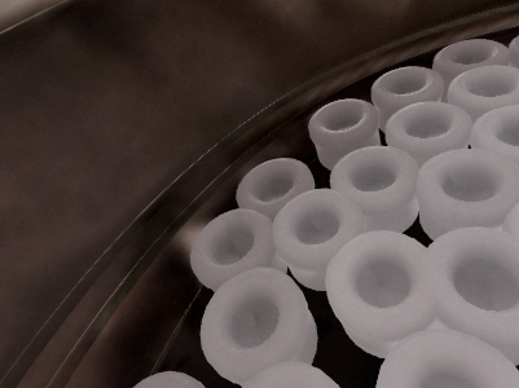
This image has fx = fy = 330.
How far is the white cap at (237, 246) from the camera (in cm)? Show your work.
True span ≈ 2.3 cm
Endpoints: (190, 259), (272, 238)
Span in the image = √((272 − 190)² + (259 − 238)²) = 85 px
Depth = focal length × true span ÷ span in the image = 330 × 2.3 ÷ 85 = 8.9 cm
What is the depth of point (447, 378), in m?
0.057
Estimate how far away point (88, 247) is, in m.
0.083
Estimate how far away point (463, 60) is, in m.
0.123
